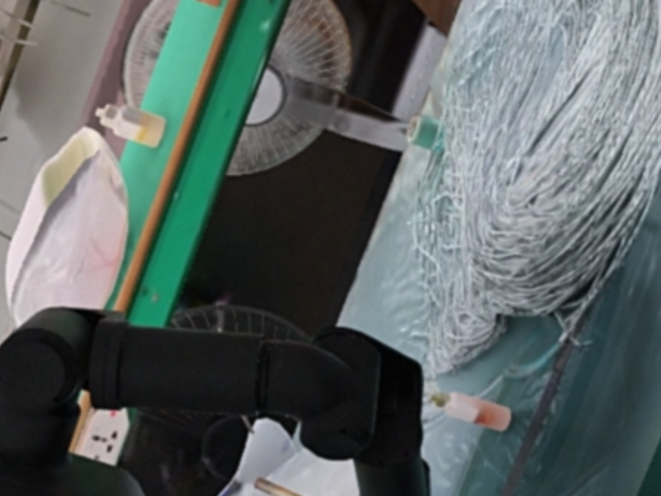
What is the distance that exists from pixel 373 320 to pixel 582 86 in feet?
2.559

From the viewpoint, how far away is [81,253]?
8.252ft

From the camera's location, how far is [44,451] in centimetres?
198.1

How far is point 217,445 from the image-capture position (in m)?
3.565

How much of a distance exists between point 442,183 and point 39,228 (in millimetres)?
765

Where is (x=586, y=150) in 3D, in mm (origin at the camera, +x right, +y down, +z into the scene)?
(331, -127, 2473)

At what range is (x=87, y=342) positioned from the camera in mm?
2014

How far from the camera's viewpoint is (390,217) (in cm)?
330.6

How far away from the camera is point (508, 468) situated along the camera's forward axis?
2.545m

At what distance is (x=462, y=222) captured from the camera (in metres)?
2.721

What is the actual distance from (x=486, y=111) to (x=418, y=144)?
1.058ft

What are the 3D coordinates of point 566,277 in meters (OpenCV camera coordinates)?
(0.303, 0.038, 2.460)

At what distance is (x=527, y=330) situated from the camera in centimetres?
262.5

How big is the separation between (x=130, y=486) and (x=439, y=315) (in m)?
1.002

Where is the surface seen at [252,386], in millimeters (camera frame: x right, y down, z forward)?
(-78, 139, 1954)

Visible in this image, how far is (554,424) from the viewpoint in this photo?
2.457 meters
